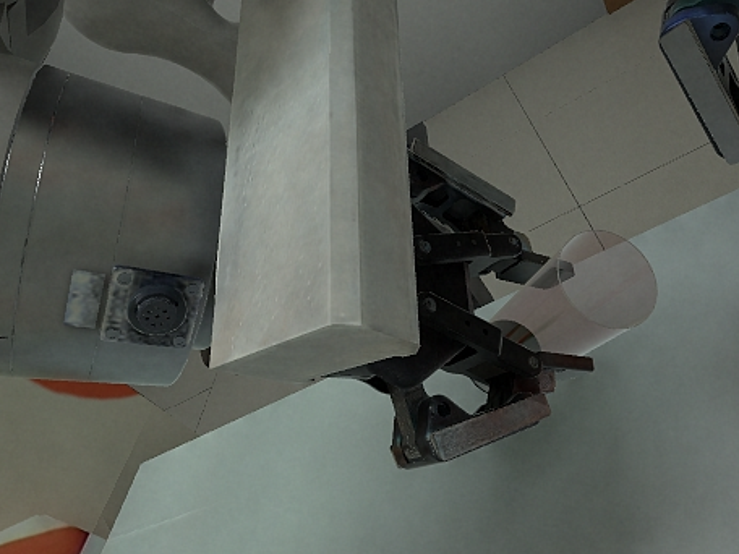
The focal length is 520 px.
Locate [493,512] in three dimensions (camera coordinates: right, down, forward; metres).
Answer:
(0.073, 0.138, 0.296)

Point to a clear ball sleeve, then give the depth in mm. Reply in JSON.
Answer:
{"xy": [602, 272], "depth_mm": 241}

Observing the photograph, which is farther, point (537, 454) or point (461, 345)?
point (537, 454)

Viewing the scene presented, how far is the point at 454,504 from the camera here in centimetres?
31.5

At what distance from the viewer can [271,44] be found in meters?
0.12

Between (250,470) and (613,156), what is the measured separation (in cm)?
169.5

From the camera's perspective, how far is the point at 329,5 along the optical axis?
0.357ft

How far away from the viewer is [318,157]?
96mm

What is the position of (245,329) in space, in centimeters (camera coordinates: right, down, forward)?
(-2.2, 1.0, 9.6)

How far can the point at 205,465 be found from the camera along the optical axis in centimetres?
50.4

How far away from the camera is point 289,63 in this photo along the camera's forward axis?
0.11 meters

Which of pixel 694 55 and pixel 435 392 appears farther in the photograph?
pixel 435 392

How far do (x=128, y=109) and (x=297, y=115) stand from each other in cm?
6.4

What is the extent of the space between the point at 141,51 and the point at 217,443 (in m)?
0.39

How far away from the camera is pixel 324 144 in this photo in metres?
0.10

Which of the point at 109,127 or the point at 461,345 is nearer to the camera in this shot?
the point at 109,127

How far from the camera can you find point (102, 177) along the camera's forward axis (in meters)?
0.13

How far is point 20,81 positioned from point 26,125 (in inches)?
0.57
